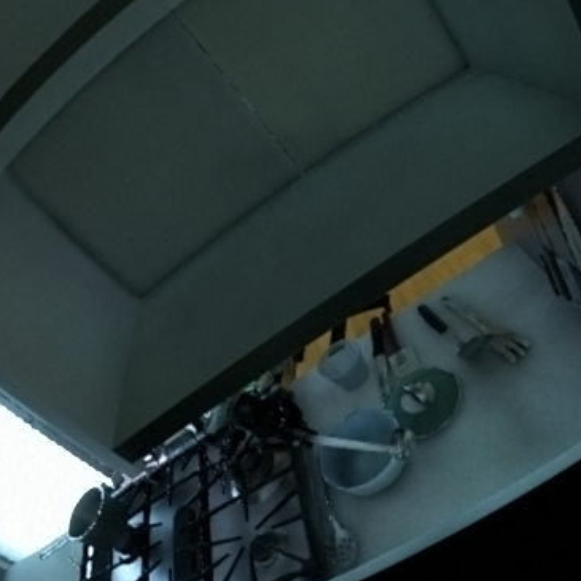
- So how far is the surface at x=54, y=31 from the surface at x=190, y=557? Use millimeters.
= 1092
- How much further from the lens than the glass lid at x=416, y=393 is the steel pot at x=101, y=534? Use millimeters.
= 221
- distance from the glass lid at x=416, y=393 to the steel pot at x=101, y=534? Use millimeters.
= 887
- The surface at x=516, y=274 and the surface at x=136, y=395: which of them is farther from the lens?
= surface at x=516, y=274
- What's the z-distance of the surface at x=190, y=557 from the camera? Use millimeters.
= 1084
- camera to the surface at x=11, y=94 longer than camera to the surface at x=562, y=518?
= No.
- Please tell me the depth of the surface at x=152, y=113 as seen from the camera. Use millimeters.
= 627
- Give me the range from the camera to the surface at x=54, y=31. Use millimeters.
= 550
